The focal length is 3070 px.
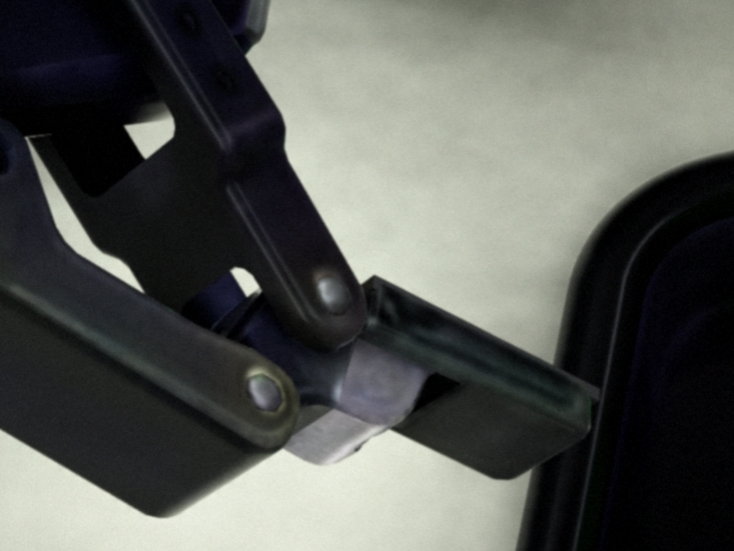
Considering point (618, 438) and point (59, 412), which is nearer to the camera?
point (59, 412)

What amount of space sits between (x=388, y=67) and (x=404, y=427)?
213 mm

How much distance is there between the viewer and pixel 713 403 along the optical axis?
568mm

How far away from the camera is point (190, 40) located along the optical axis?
387mm

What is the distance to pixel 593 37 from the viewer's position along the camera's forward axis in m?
0.62

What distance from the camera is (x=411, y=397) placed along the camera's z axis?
39.7cm

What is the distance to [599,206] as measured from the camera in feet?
1.96

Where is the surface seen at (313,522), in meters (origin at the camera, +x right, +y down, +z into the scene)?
(-0.010, 0.045, 0.564)

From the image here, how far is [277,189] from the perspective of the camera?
1.279 feet

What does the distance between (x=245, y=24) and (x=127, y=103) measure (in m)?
0.02

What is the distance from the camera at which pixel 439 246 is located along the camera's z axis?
0.59 meters

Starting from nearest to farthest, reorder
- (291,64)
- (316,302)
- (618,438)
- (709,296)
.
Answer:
(316,302) < (618,438) < (709,296) < (291,64)

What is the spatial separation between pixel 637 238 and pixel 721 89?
0.07m

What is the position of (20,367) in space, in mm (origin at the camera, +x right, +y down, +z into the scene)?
(-42, 11, 372)

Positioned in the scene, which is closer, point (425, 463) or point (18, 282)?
point (18, 282)

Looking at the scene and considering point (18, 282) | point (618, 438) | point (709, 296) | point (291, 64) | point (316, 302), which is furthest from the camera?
point (291, 64)

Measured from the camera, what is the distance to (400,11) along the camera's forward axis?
62.5 cm

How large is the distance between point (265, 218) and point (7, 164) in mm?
35

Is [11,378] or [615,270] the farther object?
[615,270]

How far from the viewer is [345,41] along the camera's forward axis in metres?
0.62

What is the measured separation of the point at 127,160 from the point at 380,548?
0.17 m

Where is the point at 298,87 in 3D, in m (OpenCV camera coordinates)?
(-0.014, -0.038, 0.617)
